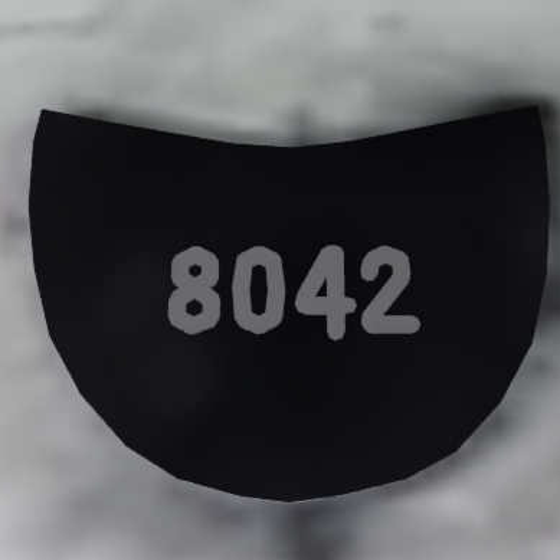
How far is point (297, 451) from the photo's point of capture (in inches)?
4.05

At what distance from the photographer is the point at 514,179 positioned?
11.0cm

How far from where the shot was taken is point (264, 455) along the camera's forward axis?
103 mm

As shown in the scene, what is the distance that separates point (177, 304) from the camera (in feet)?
0.348

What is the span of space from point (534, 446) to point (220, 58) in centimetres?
5.3

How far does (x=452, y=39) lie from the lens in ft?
0.384

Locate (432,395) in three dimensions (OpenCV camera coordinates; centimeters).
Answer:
(1.5, 1.1, 10.4)

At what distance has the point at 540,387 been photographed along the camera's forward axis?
10.7cm

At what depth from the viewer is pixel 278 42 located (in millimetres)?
117

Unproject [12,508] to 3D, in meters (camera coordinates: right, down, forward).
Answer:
(-0.026, 0.022, 0.104)

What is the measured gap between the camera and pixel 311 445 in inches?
4.05

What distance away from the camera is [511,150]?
0.111 m

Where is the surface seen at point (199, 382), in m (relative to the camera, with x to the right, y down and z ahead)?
(-0.008, 0.010, 0.105)

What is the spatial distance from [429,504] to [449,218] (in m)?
0.029
